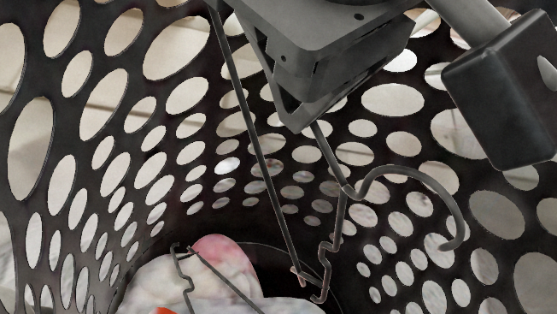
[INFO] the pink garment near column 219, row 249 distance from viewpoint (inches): 22
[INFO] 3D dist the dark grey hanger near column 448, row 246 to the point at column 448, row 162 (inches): 8
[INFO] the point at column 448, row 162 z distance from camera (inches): 16
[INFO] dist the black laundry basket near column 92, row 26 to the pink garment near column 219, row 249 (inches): 13
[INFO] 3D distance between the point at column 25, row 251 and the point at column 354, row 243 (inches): 14
